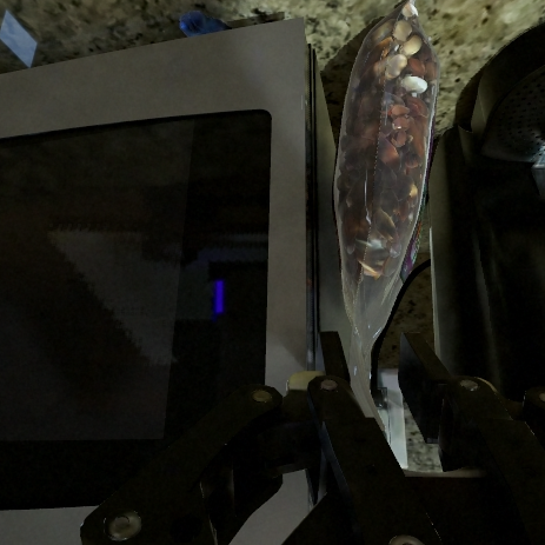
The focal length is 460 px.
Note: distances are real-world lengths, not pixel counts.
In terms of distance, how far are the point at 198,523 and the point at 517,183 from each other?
0.357 meters

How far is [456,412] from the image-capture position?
0.115m

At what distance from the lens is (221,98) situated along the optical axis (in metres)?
0.229

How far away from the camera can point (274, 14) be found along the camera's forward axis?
270mm

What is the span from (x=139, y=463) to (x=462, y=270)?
0.246 metres

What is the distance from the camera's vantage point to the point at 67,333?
8.06 inches

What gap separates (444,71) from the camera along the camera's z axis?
1.015 ft

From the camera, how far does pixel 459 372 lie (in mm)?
316

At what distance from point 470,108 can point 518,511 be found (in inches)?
13.10

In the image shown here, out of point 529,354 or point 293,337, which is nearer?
point 293,337

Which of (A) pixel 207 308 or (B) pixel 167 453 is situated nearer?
(B) pixel 167 453

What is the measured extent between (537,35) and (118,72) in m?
0.247

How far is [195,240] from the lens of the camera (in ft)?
0.676

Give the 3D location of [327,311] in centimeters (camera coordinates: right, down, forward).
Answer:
(2.8, 2.0, 23.4)

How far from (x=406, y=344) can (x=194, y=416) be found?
3.35 inches

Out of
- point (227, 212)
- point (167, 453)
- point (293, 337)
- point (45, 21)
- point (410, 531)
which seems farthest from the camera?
point (45, 21)

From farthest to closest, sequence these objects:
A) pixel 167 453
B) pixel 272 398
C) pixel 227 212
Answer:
1. pixel 227 212
2. pixel 272 398
3. pixel 167 453

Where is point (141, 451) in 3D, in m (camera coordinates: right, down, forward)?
(-0.051, 0.069, 0.179)

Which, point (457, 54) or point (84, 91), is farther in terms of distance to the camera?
point (457, 54)

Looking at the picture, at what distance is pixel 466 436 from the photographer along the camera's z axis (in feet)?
0.348

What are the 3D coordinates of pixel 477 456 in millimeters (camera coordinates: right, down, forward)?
(44, 39, 98)

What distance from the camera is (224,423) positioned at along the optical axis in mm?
107

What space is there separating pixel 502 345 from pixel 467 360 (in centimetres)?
2.6
